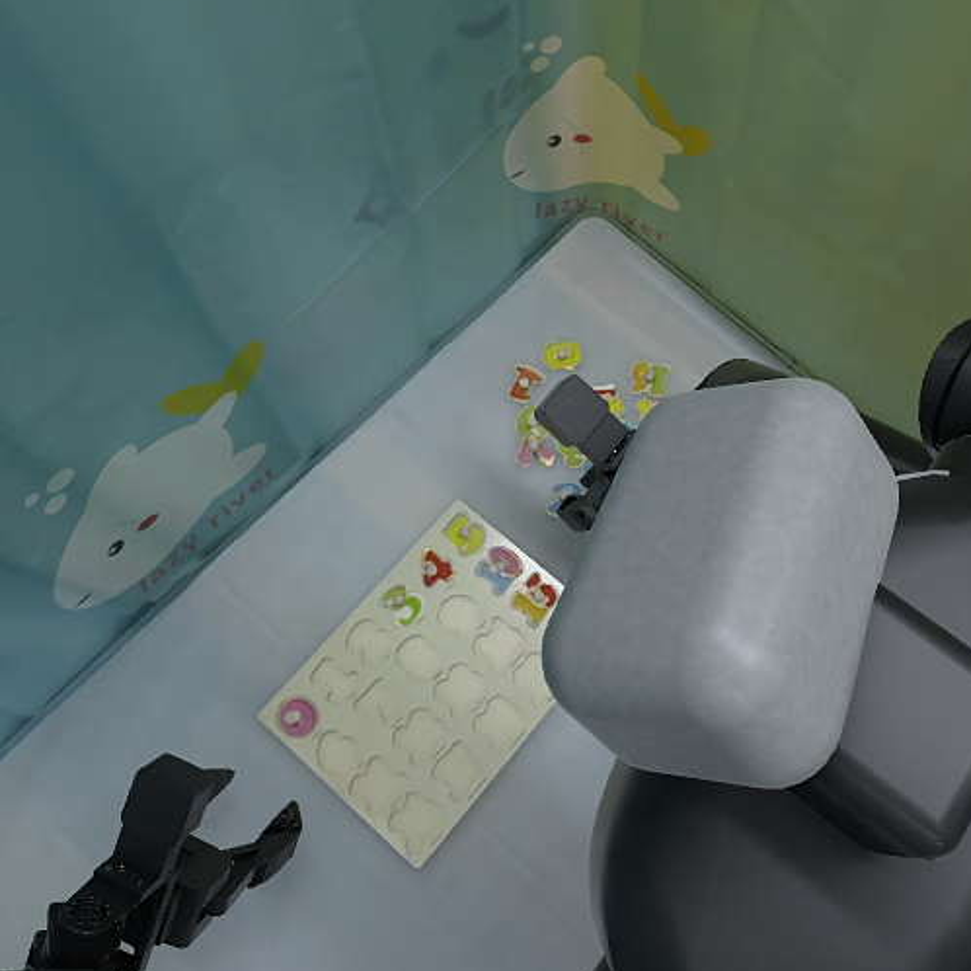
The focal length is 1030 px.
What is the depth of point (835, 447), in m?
0.393
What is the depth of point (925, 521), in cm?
50.2
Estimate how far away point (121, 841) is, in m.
0.723
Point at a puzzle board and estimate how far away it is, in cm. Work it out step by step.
Pixel: (463, 710)
Edge pixels: (358, 606), (514, 750)
Size in the image = √((514 − 358)² + (750 − 606)²) = 212 px
True size ≈ 21.7 cm
Distance = focal length × true size / size in the image = 1030 × 21.7 / 212 = 105.4 cm
